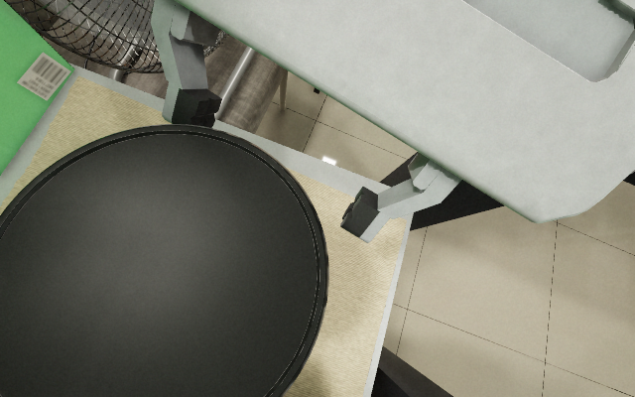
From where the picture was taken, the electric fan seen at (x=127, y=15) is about 393 mm away.
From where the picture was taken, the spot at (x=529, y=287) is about 1099 mm away.
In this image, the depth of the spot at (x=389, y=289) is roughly 253 mm.
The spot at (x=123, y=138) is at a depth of 86 mm.
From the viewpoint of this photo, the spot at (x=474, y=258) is 1092 mm away.
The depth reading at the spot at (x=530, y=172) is 83 mm.
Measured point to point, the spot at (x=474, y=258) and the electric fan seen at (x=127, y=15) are 1281 mm apart.
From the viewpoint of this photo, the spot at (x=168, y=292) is 78 mm away.
